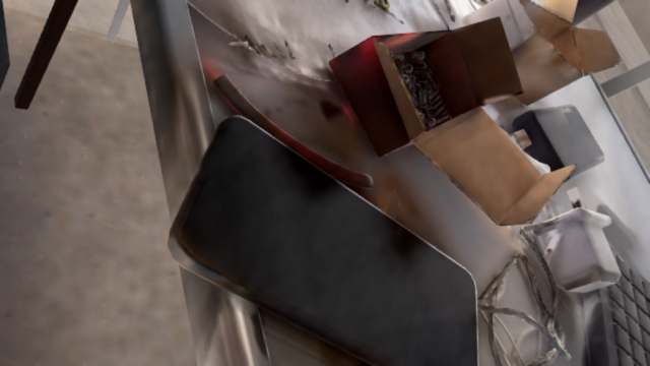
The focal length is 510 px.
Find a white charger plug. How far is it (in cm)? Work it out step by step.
Location: (568, 260)
Edges: (562, 206), (600, 287)
Apparent size = √((600 − 562)² + (287 − 206)²) = 89 px
Actual size ≈ 6.5 cm
Depth = focal length × actual size ÷ apparent size = 510 × 6.5 ÷ 89 = 37.2 cm
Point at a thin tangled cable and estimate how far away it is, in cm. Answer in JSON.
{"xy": [494, 309], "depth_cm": 26.6}
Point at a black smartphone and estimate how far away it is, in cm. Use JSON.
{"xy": [251, 238], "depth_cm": 19.4}
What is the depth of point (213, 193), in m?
0.192
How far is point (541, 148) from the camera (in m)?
0.408
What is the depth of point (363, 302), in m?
0.216
